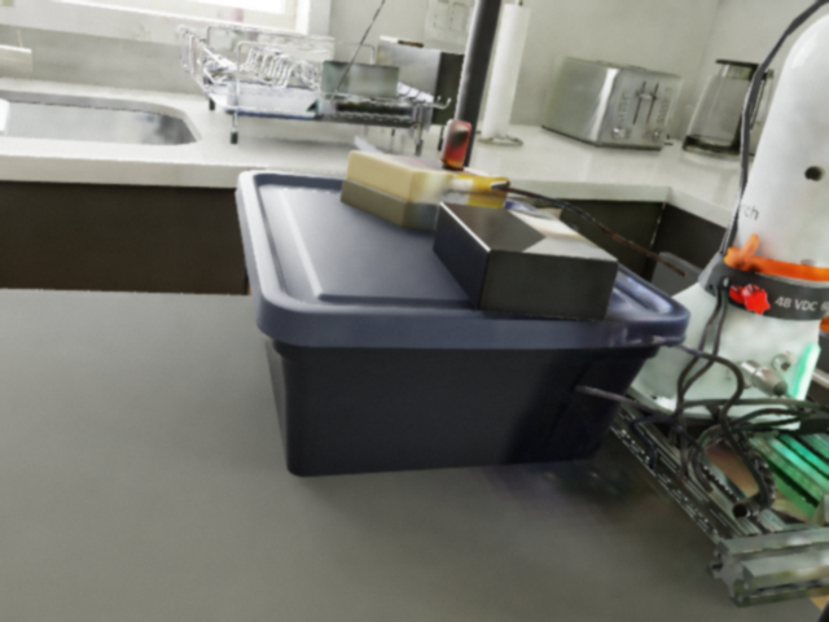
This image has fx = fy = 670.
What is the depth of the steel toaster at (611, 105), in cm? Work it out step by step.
Physical size ≈ 33.6 cm
Opposite edges: (548, 93), (672, 118)
Size in pixels = √((672 − 548)² + (118 − 93)²) = 126 px
Depth = focal length × physical size ÷ size in pixels = 670 × 33.6 ÷ 126 = 178.7 cm
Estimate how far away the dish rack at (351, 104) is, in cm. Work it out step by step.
Physical size ≈ 43.0 cm
Opposite edges: (195, 81), (432, 111)
Size in pixels = √((432 − 195)² + (111 − 81)²) = 239 px
Depth = focal length × physical size ÷ size in pixels = 670 × 43.0 ÷ 239 = 120.5 cm
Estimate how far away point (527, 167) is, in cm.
137.3
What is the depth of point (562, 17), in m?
1.870
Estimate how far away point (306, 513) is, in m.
0.525
